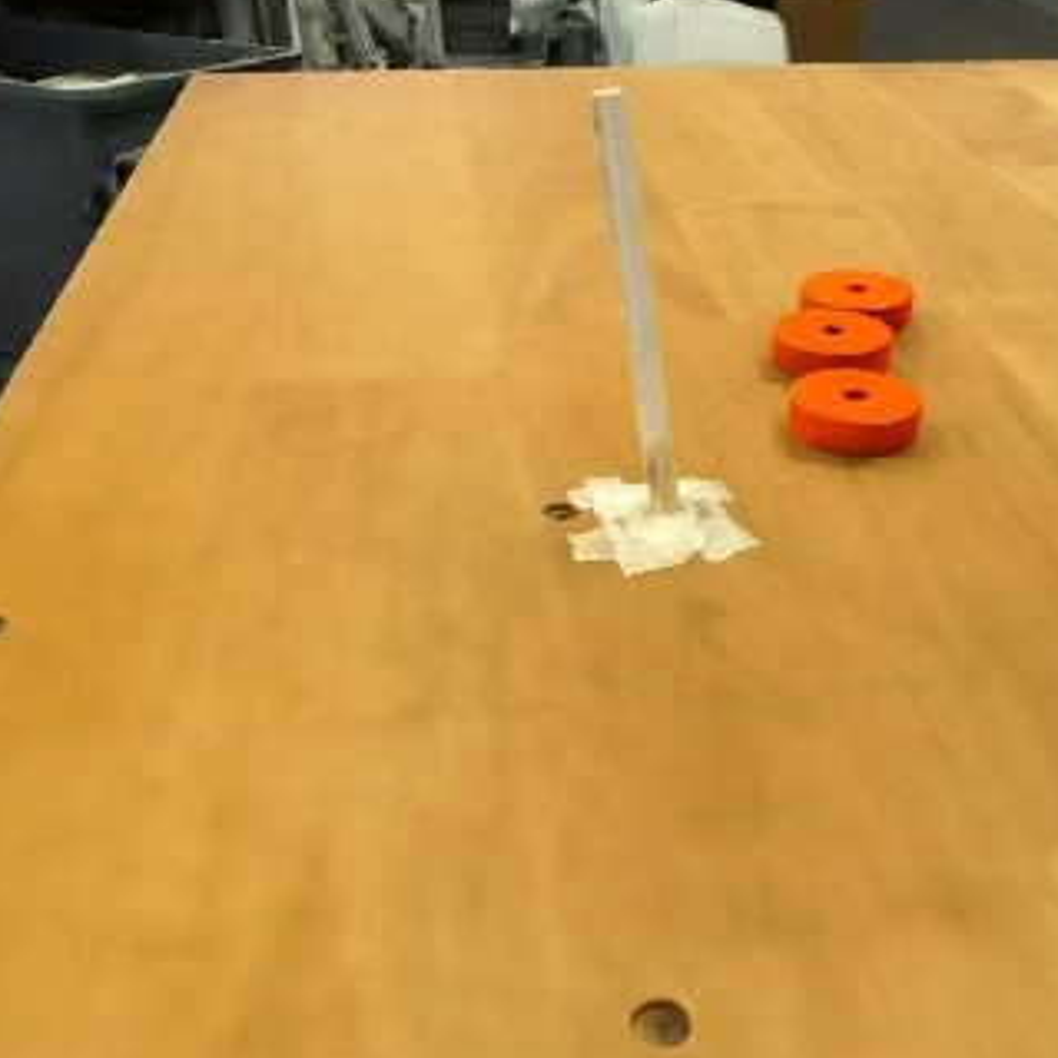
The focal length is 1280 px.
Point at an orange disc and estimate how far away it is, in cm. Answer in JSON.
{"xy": [867, 300], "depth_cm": 40.8}
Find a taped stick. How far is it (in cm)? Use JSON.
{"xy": [648, 519], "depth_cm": 31.0}
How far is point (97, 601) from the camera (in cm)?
28.3
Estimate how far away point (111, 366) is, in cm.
38.6
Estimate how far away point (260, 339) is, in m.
0.40
